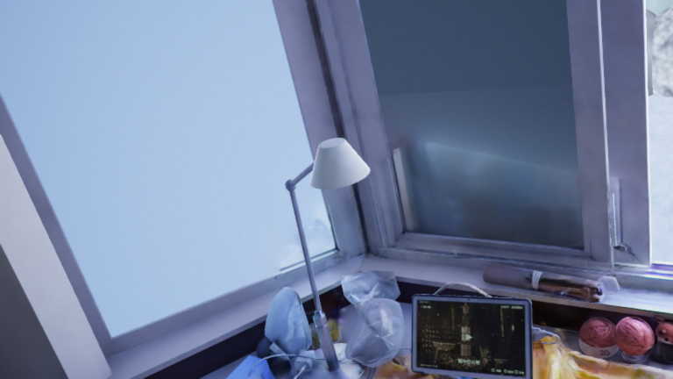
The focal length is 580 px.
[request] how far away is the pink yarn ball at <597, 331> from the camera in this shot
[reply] 1.28 m.
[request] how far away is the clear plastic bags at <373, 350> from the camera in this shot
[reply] 1.37 m.
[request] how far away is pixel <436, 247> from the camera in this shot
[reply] 1.59 m.
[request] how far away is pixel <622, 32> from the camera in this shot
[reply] 1.15 m.
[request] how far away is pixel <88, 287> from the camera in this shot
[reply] 1.48 m.
